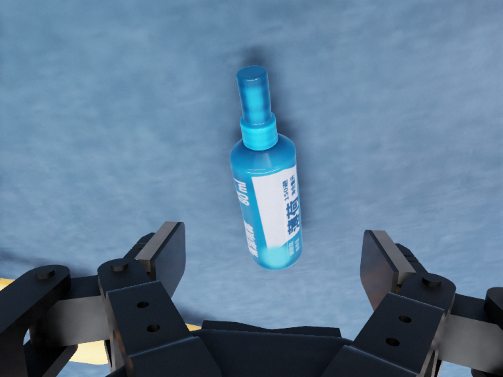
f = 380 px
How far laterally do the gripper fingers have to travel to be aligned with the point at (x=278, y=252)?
Right: 0.4 cm

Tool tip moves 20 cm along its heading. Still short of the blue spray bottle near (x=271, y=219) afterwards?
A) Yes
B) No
B

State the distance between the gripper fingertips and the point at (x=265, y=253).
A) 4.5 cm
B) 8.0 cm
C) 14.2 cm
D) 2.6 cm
C

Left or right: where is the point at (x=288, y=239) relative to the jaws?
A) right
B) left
A

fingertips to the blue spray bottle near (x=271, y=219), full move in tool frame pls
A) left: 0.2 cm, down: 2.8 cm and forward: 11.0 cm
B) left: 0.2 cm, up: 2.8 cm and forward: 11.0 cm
A

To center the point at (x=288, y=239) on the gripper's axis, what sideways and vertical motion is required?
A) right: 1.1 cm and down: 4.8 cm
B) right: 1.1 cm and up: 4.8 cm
A

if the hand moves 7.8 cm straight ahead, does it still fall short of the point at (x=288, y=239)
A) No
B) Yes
B

